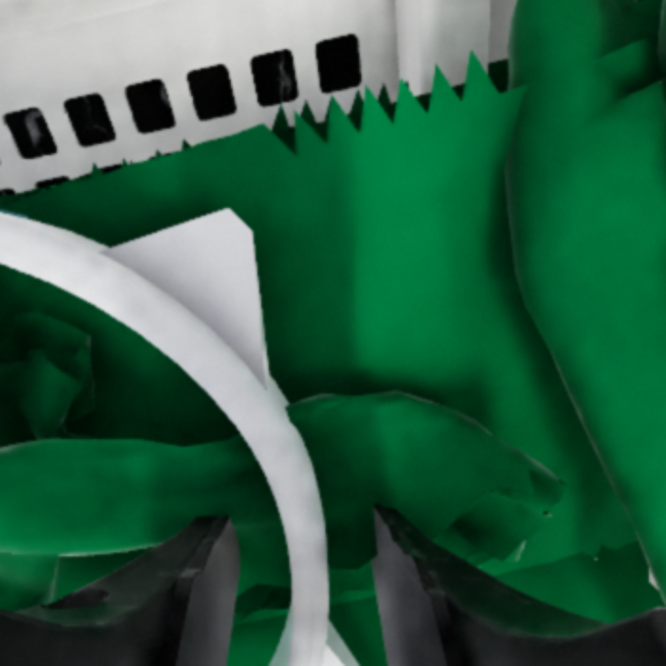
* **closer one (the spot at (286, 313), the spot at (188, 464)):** The spot at (188, 464)
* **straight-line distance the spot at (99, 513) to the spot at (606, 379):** 12 centimetres
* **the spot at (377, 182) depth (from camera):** 12 centimetres
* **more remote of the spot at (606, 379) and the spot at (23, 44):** The spot at (23, 44)
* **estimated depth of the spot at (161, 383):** 13 centimetres
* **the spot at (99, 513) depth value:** 11 centimetres
